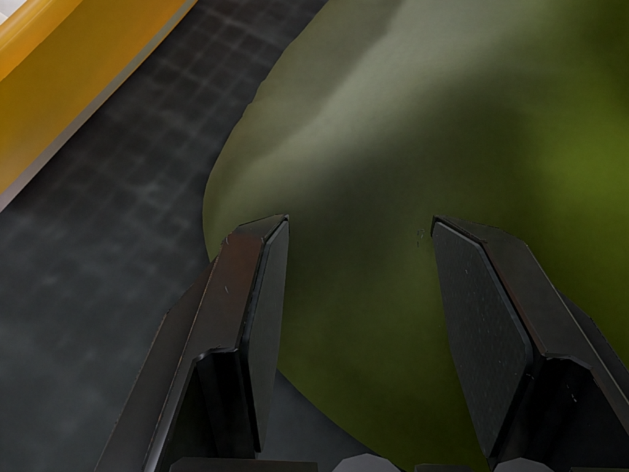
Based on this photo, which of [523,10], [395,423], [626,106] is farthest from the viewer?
[523,10]

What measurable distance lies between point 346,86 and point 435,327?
0.293ft

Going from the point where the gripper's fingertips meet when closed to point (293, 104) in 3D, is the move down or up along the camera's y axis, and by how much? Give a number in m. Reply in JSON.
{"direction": "up", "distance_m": 0.044}

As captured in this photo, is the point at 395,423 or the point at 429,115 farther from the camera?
the point at 429,115

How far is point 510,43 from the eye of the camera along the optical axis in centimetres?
14.7

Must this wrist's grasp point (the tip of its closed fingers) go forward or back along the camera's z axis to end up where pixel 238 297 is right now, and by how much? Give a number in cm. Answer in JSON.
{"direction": "back", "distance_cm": 4.3}

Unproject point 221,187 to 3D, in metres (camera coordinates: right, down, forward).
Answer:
(-0.029, -0.015, 0.137)

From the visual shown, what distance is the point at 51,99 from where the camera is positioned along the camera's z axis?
5.35 inches

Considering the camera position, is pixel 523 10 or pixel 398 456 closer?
pixel 398 456

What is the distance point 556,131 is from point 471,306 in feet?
0.257

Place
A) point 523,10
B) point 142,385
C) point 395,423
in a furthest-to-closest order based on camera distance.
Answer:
point 523,10 > point 395,423 > point 142,385

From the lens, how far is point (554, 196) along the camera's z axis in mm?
119

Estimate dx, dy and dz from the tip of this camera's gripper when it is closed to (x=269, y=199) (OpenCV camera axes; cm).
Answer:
(-2.5, -0.8, 2.4)

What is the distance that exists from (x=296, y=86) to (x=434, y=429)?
12.2 centimetres

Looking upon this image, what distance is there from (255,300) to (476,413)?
4.3cm

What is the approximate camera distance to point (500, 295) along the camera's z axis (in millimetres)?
64

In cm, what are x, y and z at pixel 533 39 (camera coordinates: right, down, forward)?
(7.5, -6.7, 14.8)

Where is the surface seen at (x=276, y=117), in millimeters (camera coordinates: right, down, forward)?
(-13, -42, 153)

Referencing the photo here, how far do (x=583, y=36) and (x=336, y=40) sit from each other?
8.4 centimetres

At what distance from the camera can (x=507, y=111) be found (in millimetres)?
130

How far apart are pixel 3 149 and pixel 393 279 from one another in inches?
4.81

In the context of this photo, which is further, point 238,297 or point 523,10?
point 523,10

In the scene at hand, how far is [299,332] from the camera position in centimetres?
11.6

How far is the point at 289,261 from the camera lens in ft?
0.398

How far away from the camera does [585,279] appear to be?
115mm

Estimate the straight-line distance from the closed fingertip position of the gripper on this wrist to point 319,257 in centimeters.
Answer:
2.1

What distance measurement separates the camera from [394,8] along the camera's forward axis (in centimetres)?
16.7
